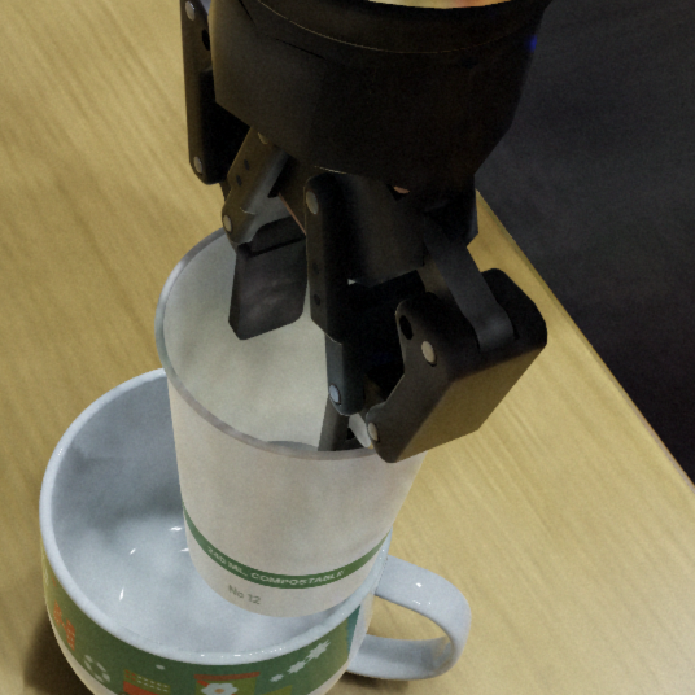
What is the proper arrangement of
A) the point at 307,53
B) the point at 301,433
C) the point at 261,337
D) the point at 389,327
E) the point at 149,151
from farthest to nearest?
the point at 149,151
the point at 301,433
the point at 261,337
the point at 389,327
the point at 307,53

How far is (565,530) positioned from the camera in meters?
0.694

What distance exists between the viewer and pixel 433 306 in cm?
38.2

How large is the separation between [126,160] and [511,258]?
18.3 centimetres

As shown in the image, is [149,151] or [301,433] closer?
[301,433]

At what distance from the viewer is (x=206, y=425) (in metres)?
0.452

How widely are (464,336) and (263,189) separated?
82mm

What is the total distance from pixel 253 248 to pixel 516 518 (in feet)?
0.859

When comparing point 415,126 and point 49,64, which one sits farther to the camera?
point 49,64

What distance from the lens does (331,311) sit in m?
0.413

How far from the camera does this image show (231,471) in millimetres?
462

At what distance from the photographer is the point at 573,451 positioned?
71.8cm

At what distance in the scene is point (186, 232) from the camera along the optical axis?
76.8cm

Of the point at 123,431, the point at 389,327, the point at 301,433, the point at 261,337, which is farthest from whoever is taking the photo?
the point at 123,431

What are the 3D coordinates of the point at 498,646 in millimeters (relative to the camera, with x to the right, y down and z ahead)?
(58, 114, 659)

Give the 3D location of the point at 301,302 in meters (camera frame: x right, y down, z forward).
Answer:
(-0.013, -0.013, 0.500)

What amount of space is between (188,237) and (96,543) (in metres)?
0.175

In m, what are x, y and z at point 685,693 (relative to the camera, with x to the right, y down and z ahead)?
(0.129, 0.132, 0.655)

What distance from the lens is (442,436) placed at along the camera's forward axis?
0.418 meters

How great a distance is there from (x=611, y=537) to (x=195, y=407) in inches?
11.60

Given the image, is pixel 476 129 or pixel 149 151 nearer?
pixel 476 129

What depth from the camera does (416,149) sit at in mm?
364

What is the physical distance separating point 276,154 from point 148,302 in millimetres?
336
